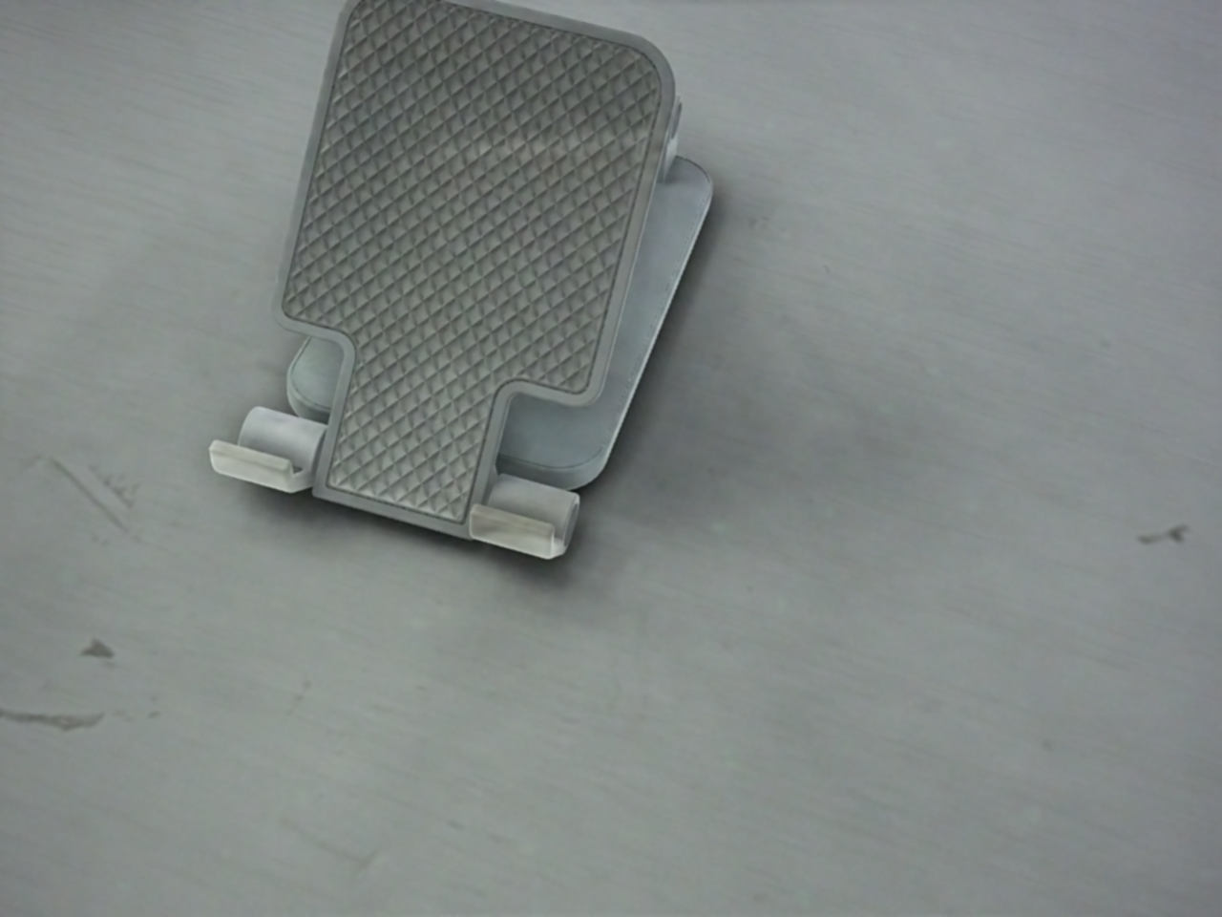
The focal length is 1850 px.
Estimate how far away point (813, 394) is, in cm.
39.0
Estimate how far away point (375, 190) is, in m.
0.341
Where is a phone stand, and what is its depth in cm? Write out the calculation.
Pixel: (478, 300)
Opposite edges: (402, 520), (552, 14)
Apparent size = √((552 - 402)² + (520 - 14)²) = 528 px
Actual size ≈ 9.7 cm
Distance = focal length × actual size / apparent size = 1850 × 9.7 / 528 = 34.0 cm
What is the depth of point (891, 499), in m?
0.370
